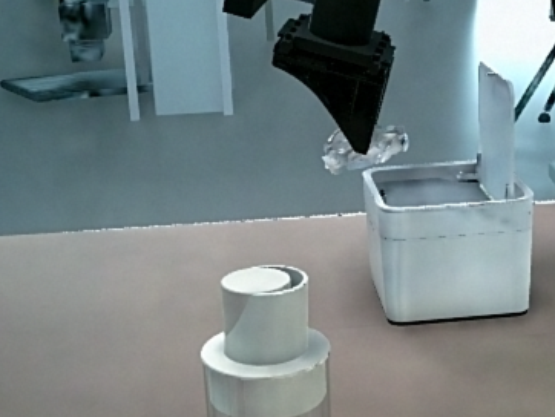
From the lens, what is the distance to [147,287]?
1.285m

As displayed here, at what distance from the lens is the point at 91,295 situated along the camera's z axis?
127.4 cm

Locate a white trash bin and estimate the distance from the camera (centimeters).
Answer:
(431,249), 111.5 centimeters

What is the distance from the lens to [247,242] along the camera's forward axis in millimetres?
1404

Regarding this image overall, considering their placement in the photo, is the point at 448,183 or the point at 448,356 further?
the point at 448,183

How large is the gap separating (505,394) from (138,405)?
0.995 feet

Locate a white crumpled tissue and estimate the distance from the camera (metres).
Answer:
[394,143], 1.091 metres

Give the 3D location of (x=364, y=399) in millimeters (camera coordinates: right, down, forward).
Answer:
(71, 157, 1000)

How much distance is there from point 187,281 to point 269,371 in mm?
758

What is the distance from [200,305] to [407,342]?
23.1 cm

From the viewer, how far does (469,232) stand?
1.111 metres

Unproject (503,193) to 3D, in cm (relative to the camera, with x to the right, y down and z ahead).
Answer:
(21.4, -1.4, 114.1)

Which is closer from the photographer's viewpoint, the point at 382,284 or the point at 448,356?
the point at 448,356

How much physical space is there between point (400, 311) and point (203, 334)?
0.188 meters

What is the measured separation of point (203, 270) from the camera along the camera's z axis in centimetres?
132.4

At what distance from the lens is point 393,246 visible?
1.114 m

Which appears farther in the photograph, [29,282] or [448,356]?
[29,282]

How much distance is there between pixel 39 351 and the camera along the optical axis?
44.88 inches

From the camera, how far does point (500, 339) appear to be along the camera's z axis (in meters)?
1.096
